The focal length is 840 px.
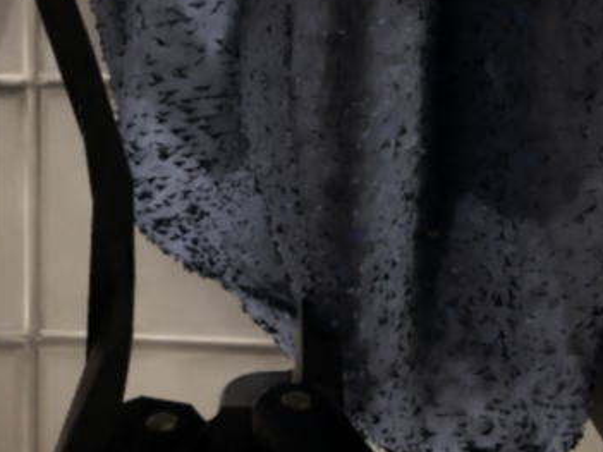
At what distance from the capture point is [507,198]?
136 mm

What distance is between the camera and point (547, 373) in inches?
5.46

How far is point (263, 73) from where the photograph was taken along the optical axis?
0.480 ft

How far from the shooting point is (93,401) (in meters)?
0.104

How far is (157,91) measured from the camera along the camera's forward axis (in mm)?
151

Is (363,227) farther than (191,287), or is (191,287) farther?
(191,287)

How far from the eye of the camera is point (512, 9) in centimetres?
12.9

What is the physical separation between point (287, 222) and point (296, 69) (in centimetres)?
3.2

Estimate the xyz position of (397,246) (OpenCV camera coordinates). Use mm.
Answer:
(16, 3, 141)

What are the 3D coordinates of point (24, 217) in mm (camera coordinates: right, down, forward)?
(-80, -2, 239)

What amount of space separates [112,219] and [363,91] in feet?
0.149

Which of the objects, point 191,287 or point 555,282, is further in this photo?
point 191,287

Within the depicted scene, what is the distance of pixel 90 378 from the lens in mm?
105

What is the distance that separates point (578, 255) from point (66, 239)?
153 millimetres

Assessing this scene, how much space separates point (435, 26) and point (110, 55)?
0.277 feet

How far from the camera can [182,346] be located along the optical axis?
0.801 feet

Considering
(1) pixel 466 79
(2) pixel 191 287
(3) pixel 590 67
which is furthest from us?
(2) pixel 191 287

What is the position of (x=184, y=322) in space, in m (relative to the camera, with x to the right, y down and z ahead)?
(-0.034, 0.028, 0.242)

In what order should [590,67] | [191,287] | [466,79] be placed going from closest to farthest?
[590,67], [466,79], [191,287]

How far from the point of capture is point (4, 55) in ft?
0.767

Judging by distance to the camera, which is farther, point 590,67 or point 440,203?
point 440,203

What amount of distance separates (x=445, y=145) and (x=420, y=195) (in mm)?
11

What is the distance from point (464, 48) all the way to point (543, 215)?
1.39 inches
